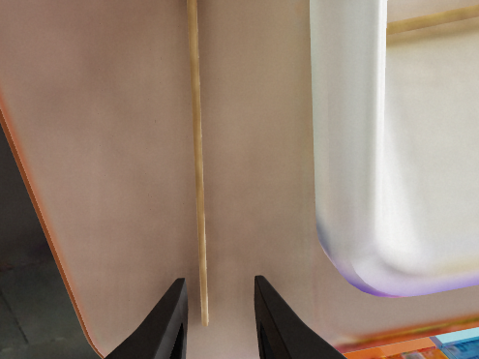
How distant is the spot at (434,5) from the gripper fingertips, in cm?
That's about 10.6 cm.

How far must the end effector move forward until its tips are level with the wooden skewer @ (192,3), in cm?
Approx. 1.7 cm.

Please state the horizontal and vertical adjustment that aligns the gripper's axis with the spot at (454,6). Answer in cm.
The gripper should go 6.0 cm to the right and 8.9 cm up.

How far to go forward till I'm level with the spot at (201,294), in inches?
I'd say 0.3 in.

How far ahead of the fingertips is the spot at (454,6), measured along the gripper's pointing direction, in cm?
Estimated 0.8 cm.

